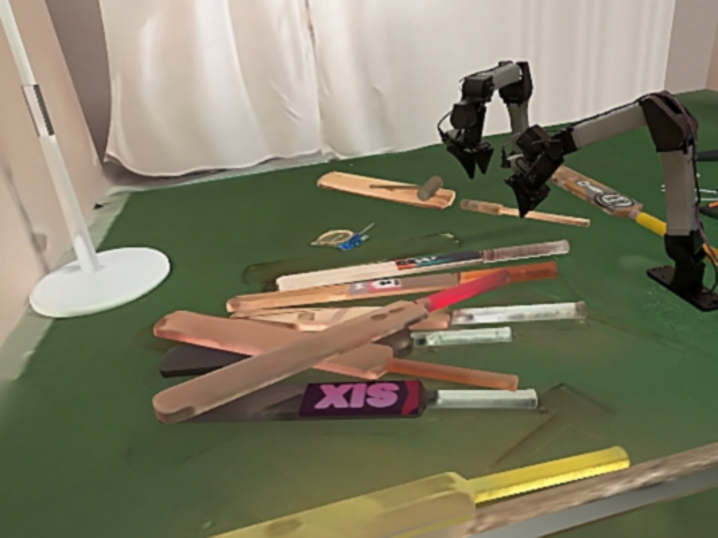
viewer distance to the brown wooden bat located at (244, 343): 117 cm
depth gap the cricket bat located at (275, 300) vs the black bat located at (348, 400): 34 cm
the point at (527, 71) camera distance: 168 cm
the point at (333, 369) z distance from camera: 108 cm
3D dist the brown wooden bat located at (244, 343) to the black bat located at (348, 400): 29 cm
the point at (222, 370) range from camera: 104 cm
